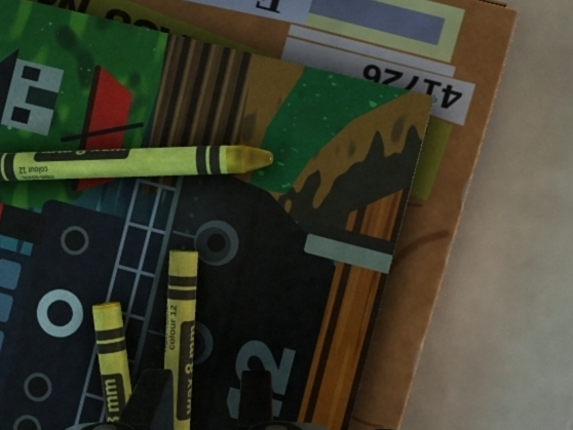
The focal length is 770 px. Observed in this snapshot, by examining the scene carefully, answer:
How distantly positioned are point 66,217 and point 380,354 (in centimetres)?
10.2

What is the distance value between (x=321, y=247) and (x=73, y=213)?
0.07 metres

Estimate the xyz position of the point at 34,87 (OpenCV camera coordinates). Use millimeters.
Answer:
(-75, -38, 227)

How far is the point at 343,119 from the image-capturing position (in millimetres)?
220

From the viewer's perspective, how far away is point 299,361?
0.725 feet

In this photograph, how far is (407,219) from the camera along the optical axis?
8.95 inches

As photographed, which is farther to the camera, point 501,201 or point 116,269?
point 501,201

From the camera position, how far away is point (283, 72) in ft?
0.73

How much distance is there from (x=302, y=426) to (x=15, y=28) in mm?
147

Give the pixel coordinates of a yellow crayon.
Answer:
(15,166)

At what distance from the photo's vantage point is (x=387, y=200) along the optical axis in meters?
0.22

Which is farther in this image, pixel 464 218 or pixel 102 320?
pixel 464 218

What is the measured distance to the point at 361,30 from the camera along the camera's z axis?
0.751 feet

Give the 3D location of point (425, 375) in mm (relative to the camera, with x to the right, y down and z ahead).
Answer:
(51, 58, 282)

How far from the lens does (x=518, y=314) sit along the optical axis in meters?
0.28

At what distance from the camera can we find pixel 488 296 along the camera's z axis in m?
0.28

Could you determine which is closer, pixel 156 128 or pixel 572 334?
pixel 156 128

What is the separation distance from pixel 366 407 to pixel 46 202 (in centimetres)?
11.3
